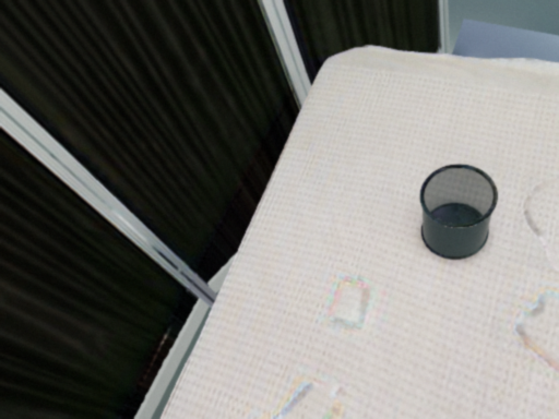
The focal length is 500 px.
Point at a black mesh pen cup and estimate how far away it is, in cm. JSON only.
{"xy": [460, 228], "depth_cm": 58.7}
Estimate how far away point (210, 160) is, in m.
1.190
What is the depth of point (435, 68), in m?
0.830
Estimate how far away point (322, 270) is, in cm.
70.6
